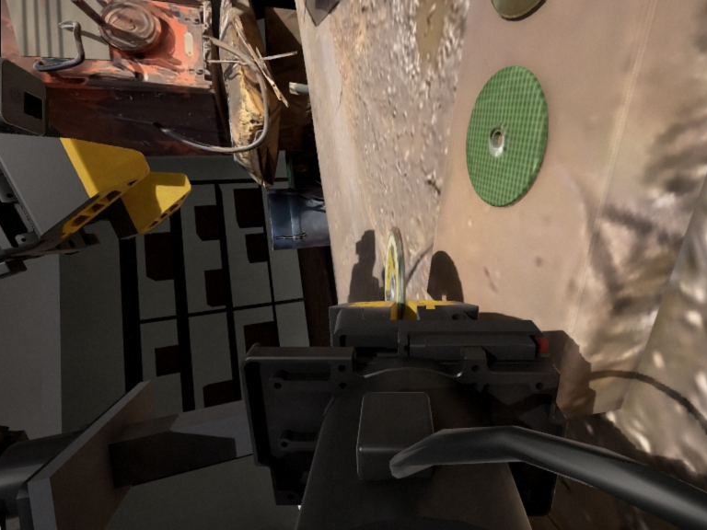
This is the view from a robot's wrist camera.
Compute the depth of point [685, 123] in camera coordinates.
About 0.130m.
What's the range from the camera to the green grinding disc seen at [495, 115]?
About 0.196m.
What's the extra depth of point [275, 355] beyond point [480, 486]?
About 0.039m.
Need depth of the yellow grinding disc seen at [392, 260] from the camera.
About 0.241m.
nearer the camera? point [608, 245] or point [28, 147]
Point [608, 245].
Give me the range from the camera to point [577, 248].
About 0.152m.
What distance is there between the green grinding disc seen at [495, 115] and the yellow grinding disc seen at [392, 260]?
About 0.109m.
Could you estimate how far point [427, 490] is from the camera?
About 0.067m.
